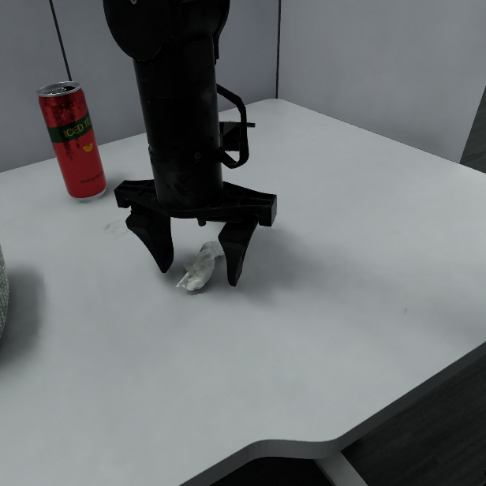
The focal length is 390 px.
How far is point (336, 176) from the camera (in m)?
0.53
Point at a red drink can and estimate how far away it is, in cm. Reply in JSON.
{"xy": [69, 134], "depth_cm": 48.5}
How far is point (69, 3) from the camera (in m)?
0.58
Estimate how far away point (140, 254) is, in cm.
43.4
